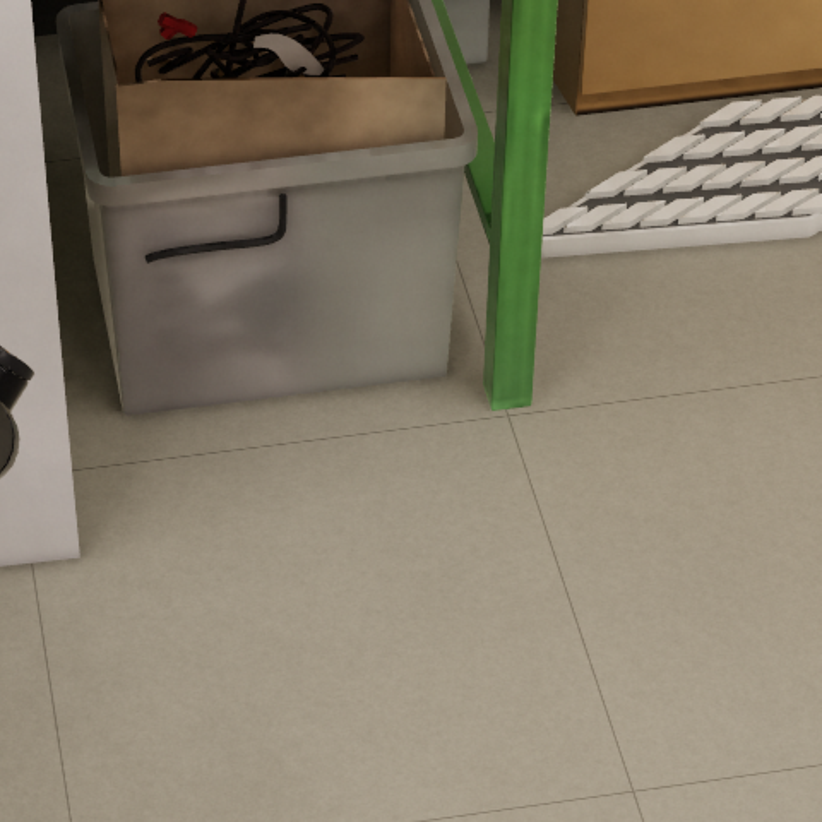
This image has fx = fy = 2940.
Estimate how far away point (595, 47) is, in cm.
392.9
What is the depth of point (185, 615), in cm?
335.7
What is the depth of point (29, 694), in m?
3.272
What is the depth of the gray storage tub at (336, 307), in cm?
341.3
